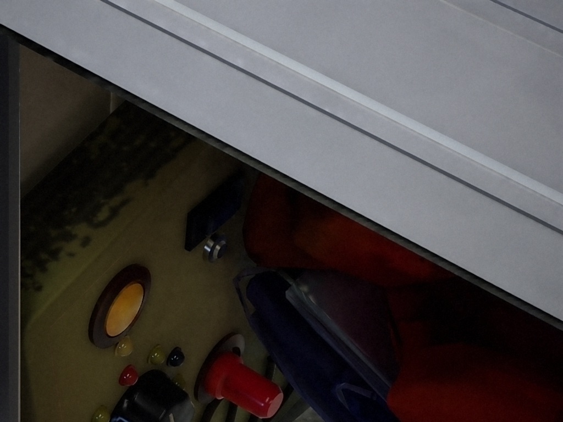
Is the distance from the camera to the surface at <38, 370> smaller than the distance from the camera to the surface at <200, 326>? yes
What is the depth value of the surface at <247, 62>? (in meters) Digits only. 0.252
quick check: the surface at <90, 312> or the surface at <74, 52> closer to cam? surface at <74, 52>
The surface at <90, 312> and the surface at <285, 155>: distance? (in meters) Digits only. 0.140
